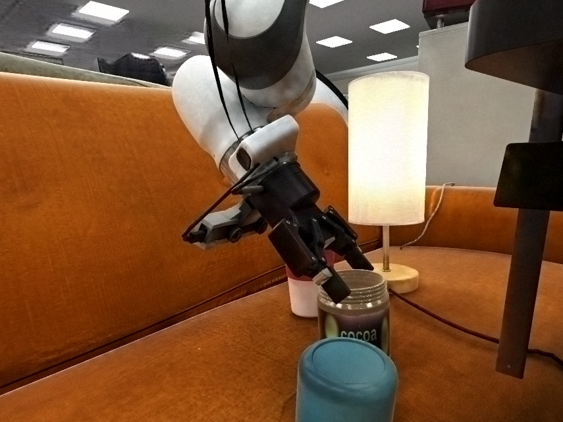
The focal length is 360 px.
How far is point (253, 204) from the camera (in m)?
0.440
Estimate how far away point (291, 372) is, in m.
0.428
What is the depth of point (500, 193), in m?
0.246
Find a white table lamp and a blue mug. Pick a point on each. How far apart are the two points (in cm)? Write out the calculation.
White table lamp: at (394, 149), depth ~ 59.4 cm
Blue mug: at (353, 396), depth ~ 26.2 cm
Offset in the image plane ~ 29.3 cm
Depth offset = 59.4 - 26.2 = 33.2 cm
Distance = sqrt(offset in the image plane**2 + depth offset**2) = sqrt(29.3**2 + 33.2**2) = 44.3 cm
